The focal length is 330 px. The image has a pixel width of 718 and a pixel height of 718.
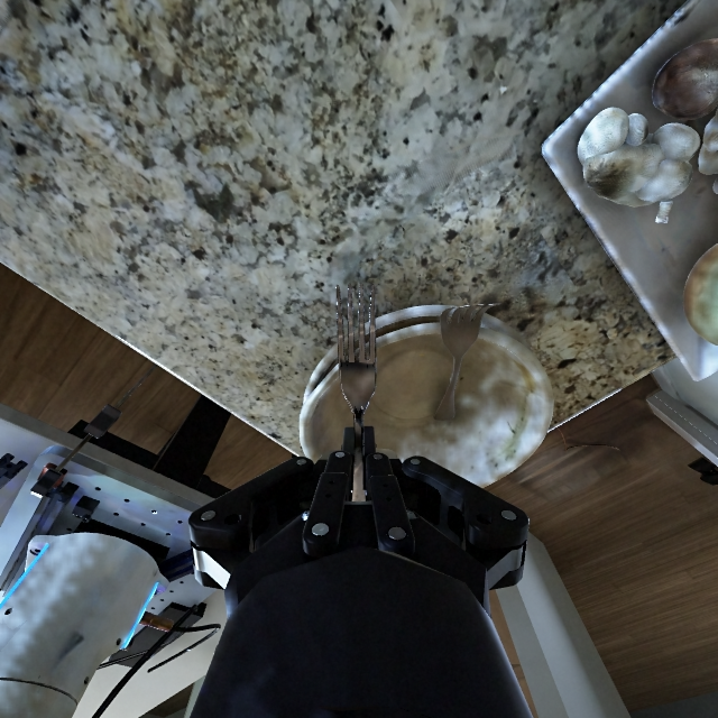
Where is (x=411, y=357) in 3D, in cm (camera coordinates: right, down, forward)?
(4.7, -0.2, 29.9)

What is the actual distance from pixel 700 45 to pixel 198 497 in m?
0.642

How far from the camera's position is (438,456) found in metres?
0.343

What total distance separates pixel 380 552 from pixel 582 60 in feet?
1.004

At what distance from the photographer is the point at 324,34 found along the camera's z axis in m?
0.205

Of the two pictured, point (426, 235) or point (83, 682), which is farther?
point (83, 682)

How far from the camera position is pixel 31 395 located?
4.730ft

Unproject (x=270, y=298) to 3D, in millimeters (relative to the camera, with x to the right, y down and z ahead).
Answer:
(-77, -52, 291)

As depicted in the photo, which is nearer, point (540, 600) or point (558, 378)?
point (558, 378)

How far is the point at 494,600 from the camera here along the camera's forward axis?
152.2cm

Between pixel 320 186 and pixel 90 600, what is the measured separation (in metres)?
0.526

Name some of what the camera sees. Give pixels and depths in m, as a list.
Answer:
- garlic bulb [605, 143]: 0.193 m
- silver fork [359, 380]: 0.203 m

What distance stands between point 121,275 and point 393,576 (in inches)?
12.27

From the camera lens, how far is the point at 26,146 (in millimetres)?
231

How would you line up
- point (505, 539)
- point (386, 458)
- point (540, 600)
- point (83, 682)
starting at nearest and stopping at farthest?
point (505, 539)
point (386, 458)
point (83, 682)
point (540, 600)

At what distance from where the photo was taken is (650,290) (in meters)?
0.270

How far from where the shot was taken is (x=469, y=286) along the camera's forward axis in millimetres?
289

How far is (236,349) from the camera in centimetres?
31.6
